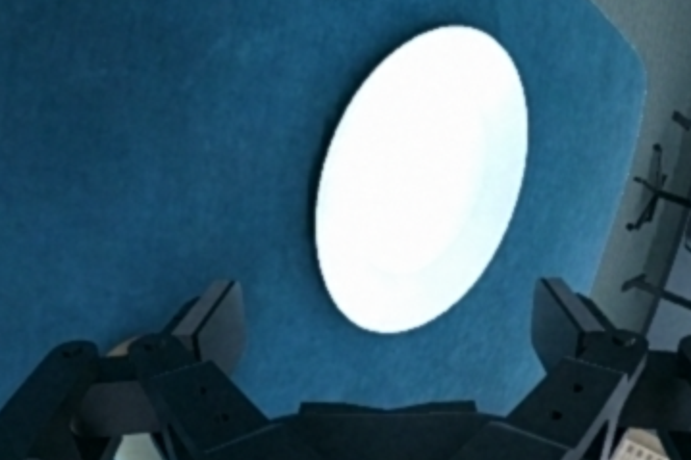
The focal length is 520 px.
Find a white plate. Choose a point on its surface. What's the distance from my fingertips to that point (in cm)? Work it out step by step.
Where the fingertips would meet: at (388, 303), depth ~ 15.3 cm
White plate: at (391, 153), depth ~ 30.8 cm
Ahead = object depth - fingertip depth = 30.8 - 15.3 = 15.5 cm
Right of the fingertips ~ -0.2 cm
Down from the fingertips ~ -6.1 cm
Total distance = sqrt(ahead**2 + right**2 + down**2) = sqrt(15.5**2 + (-0.2)**2 + (-6.1)**2) = 16.7 cm
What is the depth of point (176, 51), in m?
0.19
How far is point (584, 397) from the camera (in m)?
0.07
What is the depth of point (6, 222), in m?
0.16
